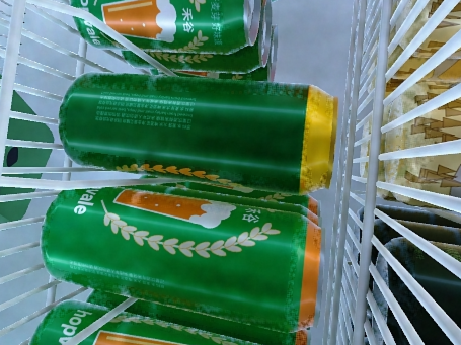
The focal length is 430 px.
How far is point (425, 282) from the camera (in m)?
0.196
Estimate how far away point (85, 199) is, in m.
0.267
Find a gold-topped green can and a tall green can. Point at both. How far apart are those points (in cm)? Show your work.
Gold-topped green can: pixel (283, 137), depth: about 22.7 cm
Tall green can: pixel (235, 243), depth: about 23.0 cm
Offset in the image plane: about 6.2 cm
Depth offset = 23.0 - 22.7 = 0.3 cm
Straight-line distance = sqrt(offset in the image plane^2 + depth offset^2) = sqrt(6.2^2 + 0.3^2) = 6.2 cm
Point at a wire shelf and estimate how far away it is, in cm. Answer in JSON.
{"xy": [79, 71], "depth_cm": 30.6}
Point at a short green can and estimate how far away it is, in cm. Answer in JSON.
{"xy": [219, 3], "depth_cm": 24.1}
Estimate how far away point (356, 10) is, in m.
0.507
